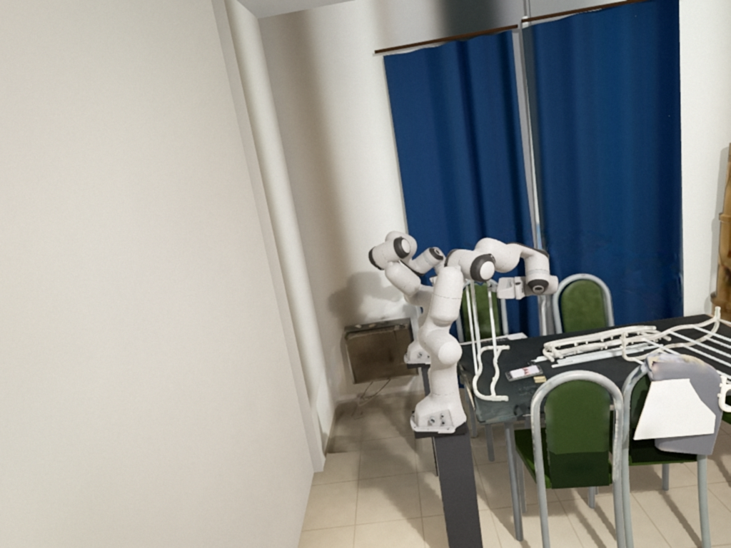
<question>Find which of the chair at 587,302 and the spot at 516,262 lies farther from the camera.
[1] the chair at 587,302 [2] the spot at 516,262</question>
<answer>[1]</answer>
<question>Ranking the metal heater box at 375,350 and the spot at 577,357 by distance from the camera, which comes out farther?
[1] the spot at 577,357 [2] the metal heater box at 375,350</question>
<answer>[2]</answer>
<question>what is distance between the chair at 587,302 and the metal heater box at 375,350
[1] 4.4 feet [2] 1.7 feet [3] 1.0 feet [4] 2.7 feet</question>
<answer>[1]</answer>
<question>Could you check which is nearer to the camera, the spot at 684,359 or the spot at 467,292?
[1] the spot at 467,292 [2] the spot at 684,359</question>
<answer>[2]</answer>
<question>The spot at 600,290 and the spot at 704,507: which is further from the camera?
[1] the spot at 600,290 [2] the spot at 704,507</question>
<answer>[1]</answer>
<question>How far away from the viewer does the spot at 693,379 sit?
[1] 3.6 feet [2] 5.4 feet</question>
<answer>[2]</answer>
